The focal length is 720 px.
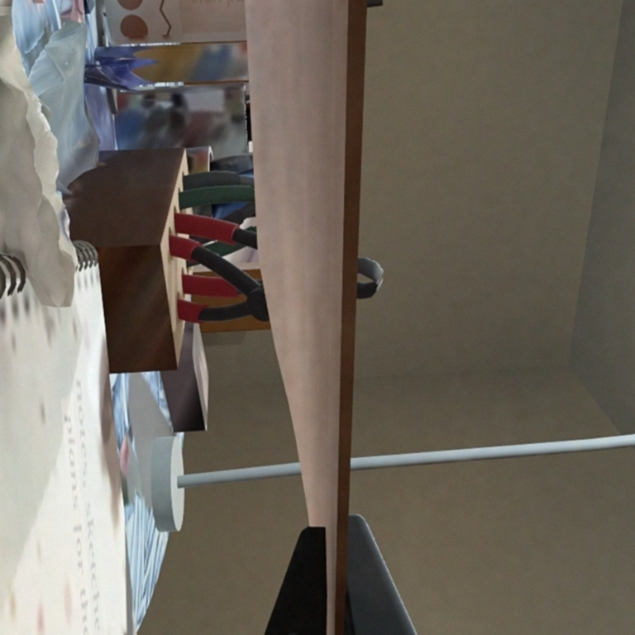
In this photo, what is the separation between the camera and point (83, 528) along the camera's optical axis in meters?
0.343

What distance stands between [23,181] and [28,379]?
7.7 cm

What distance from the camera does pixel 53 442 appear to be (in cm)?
30.4

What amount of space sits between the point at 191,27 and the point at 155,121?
0.086 m

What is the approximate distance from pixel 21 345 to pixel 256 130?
12.5 centimetres

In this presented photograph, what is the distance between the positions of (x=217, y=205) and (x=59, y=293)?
34.4cm

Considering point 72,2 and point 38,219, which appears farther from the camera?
point 72,2

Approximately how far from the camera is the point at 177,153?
0.542m

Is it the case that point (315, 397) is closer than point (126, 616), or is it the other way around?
point (315, 397)

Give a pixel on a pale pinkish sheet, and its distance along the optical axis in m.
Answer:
(308, 293), 0.171 m

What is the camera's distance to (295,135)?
0.570 ft

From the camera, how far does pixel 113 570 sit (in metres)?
0.397

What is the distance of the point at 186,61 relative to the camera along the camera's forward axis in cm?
63.2

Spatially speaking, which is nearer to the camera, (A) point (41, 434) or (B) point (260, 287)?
(A) point (41, 434)

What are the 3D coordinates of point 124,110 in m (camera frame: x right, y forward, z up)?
(-0.172, 0.645, 0.185)

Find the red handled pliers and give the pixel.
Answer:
(256,298)

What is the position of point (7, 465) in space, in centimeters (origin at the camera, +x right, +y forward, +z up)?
(-10.8, 25.2, -5.1)

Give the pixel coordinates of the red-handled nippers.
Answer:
(197, 227)

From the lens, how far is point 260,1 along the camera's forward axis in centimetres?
23.1

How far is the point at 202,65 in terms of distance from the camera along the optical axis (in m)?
0.634

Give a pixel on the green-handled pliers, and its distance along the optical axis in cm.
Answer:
(217, 193), 51.2 cm
